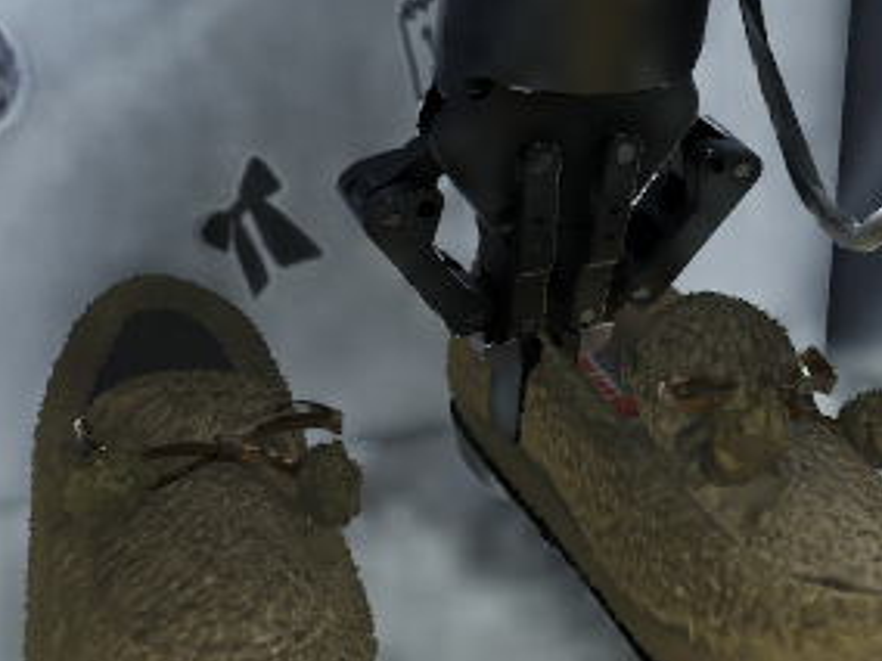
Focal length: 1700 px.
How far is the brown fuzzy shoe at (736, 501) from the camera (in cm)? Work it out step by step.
Physical size ≈ 10.0 cm
Opposite edges: (608, 616), (858, 394)
Size in pixels = sqrt((858 - 608)^2 + (616 - 394)^2) = 334 px
Depth = focal length * physical size / size in pixels = 1700 * 10.0 / 334 = 50.9 cm
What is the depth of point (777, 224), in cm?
71.3
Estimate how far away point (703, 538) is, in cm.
46.5
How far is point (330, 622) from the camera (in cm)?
44.3
